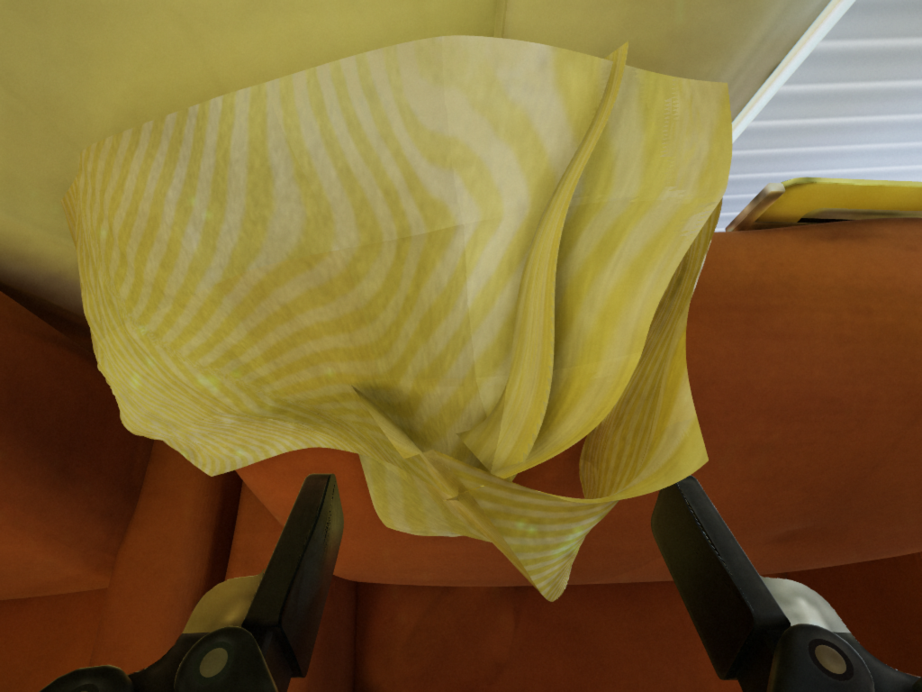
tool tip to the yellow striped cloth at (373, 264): 7 cm
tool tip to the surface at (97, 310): 17 cm
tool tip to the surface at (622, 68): 11 cm
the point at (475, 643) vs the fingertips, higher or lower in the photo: lower
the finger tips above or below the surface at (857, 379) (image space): below
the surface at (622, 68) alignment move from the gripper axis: right by 3 cm and up by 10 cm
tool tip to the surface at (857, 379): 21 cm
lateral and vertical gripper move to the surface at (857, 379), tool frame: right by 19 cm and down by 3 cm
